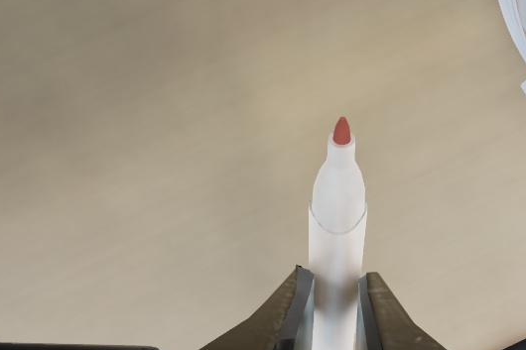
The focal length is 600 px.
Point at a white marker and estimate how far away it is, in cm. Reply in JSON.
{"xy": [336, 188], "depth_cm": 11.5}
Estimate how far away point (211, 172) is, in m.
0.190
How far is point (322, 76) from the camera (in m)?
0.180
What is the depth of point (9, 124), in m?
0.158
